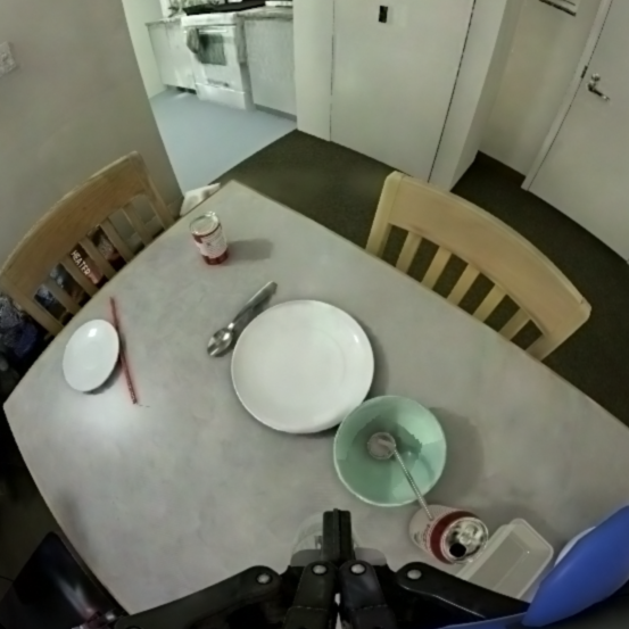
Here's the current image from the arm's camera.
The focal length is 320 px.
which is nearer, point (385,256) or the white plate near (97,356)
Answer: the white plate near (97,356)
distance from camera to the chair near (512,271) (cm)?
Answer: 45.9 cm
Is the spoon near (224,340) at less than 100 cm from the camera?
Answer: yes
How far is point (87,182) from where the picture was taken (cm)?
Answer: 51.6 cm
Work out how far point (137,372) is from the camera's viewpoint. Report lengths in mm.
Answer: 469 mm
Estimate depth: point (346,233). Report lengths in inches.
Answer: 62.1 in
